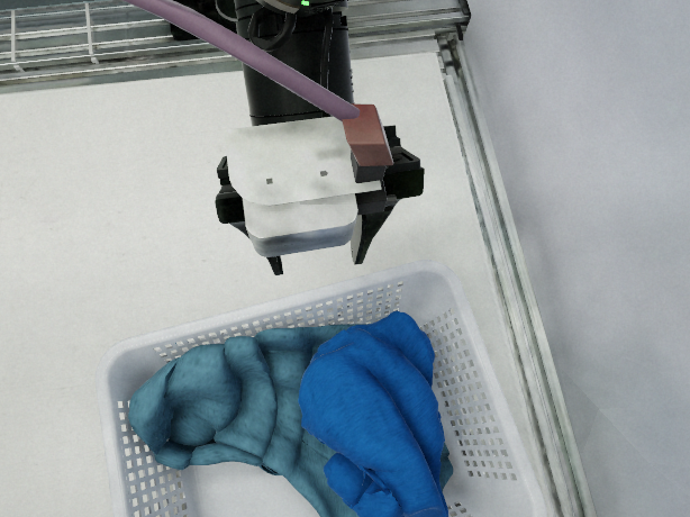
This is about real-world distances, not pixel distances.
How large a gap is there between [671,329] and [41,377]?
627mm

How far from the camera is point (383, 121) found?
0.655 m

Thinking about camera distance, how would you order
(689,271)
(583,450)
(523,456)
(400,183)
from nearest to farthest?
(400,183), (689,271), (523,456), (583,450)

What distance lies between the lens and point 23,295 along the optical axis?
562mm

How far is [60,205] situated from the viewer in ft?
1.963

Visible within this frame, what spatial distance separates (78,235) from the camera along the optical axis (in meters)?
0.587

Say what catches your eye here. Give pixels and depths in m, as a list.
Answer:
- white plastic basket [119, 372]: 0.453 m
- blue cloth [398, 434]: 0.399 m

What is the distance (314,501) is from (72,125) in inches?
21.50

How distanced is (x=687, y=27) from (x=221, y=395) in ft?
1.590

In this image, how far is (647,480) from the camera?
1.548 feet

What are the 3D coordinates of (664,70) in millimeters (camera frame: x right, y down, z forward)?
(248, -146, 380)

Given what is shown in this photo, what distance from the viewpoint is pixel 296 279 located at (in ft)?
1.910

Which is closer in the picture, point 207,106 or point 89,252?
point 89,252

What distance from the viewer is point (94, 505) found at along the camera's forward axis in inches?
19.64

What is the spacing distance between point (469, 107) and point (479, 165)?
0.338ft

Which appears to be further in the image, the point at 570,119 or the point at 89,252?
the point at 89,252

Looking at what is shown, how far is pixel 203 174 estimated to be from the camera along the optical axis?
0.619 meters

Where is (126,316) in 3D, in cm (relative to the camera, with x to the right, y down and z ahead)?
(-25.1, 6.7, 56.0)
